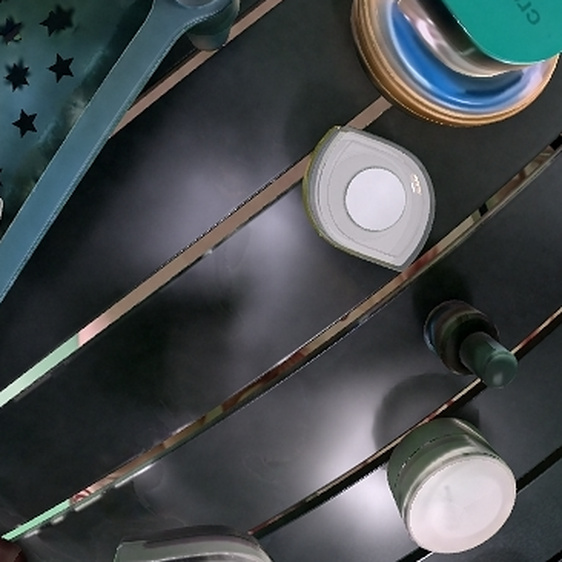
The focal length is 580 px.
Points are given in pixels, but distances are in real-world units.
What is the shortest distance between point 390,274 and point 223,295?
73mm

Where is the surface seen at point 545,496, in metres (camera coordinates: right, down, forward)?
(0.142, 0.115, 0.273)

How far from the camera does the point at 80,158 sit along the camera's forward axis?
0.16 metres

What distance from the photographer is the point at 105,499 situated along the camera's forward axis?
26.3 cm

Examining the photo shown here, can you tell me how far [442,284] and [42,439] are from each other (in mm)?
200

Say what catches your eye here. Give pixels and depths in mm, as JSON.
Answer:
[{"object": "small dropper bottle", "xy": [446, 341], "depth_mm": 224}, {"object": "open cream jar", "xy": [364, 203], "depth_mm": 205}]

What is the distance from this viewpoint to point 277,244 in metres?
0.24

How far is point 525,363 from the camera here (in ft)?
0.85

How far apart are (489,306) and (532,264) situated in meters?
0.03

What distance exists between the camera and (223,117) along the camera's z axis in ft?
0.77

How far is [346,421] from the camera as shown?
0.26 metres

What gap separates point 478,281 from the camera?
0.25 meters

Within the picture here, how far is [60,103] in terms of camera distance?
190 millimetres

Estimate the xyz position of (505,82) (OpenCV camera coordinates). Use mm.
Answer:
(86, -70, 196)

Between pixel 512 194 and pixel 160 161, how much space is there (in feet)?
0.52
